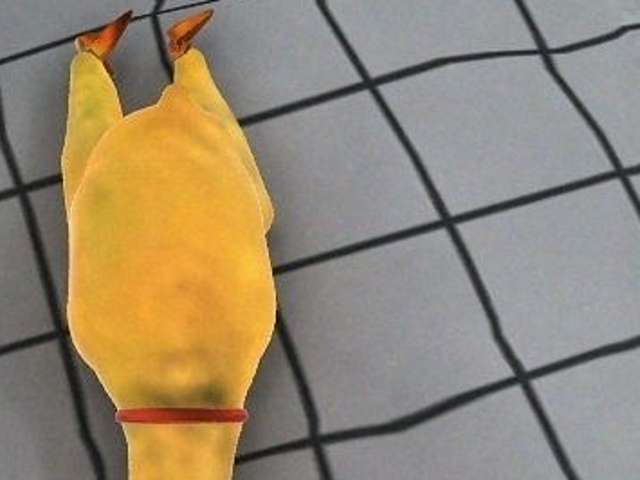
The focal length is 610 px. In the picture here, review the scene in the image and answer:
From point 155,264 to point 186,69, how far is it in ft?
0.198

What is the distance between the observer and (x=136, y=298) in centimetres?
10.4

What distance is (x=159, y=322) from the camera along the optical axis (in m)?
0.104

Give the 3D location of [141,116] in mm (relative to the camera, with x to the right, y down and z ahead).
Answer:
(-35, -25, 118)

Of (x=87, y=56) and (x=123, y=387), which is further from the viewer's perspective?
(x=87, y=56)

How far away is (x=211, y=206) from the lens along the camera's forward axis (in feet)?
0.368

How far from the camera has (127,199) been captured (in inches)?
4.23

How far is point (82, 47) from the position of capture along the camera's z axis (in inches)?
5.58

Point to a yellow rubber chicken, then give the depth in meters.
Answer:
(190, 349), 0.107 meters

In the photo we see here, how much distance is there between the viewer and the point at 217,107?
14.1cm

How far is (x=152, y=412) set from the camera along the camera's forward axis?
104 mm

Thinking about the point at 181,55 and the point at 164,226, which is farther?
the point at 181,55

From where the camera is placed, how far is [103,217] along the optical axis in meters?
0.108

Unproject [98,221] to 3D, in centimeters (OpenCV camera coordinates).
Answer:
(-4.1, -0.4, 10.8)

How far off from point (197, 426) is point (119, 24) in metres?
0.097

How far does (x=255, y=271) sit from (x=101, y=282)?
2.9 centimetres
